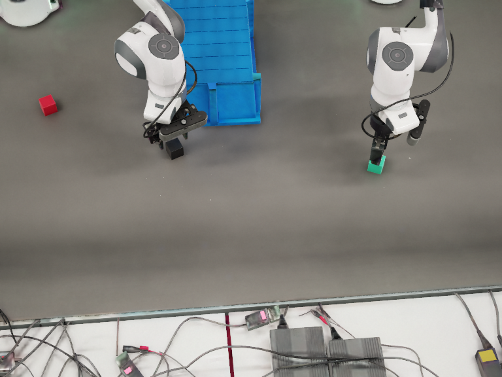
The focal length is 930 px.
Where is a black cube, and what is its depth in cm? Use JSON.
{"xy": [176, 145], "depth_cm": 236.3}
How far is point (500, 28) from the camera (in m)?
2.65
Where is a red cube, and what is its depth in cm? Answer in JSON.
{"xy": [45, 103], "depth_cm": 243.8}
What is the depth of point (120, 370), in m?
2.05
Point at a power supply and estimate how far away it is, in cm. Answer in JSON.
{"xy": [374, 345], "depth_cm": 204.0}
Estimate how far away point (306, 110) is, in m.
2.48
